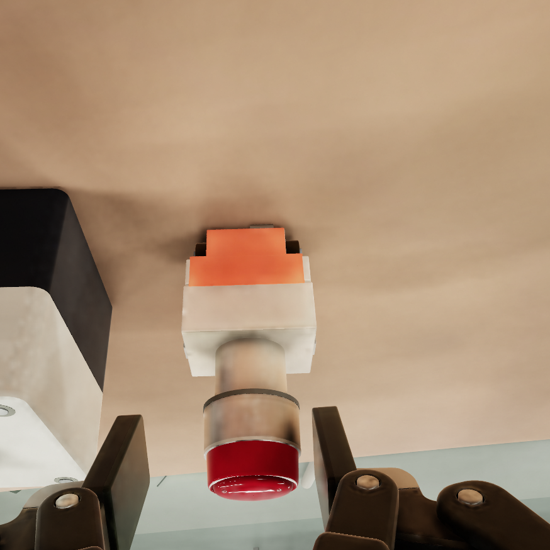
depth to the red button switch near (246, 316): 16.8 cm
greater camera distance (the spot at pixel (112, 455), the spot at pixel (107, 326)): the spot at pixel (107, 326)
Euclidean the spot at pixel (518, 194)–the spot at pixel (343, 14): 8.5 cm
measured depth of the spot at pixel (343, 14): 12.9 cm
